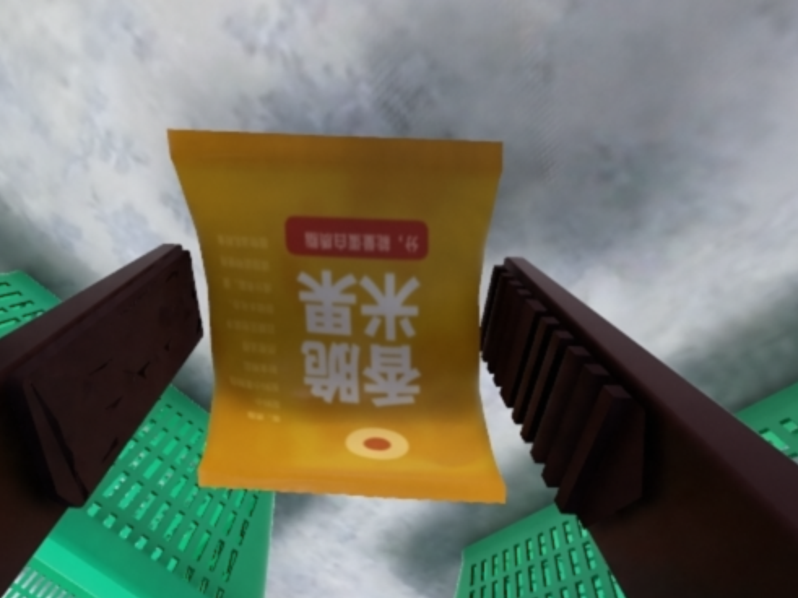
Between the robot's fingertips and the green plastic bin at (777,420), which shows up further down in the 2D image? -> the green plastic bin at (777,420)
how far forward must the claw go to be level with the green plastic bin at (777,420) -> 3.4cm
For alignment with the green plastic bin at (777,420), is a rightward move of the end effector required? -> yep
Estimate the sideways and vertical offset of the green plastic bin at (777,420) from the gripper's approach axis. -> right 16.1cm, down 6.6cm
